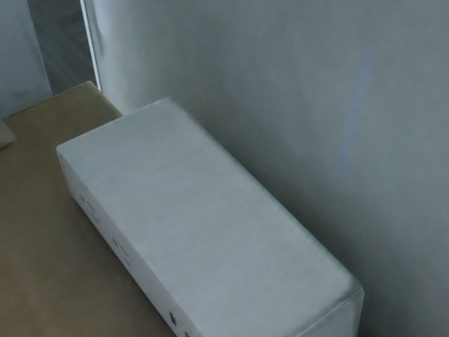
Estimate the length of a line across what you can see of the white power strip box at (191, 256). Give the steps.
Physical size ≈ 8.9 cm
Edge pixels: (144, 293), (272, 196)
Size in the image = sqrt((272 - 144)^2 + (293 - 196)^2) = 161 px
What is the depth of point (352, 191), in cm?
27.6
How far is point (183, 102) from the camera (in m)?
0.383
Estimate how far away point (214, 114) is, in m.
0.355
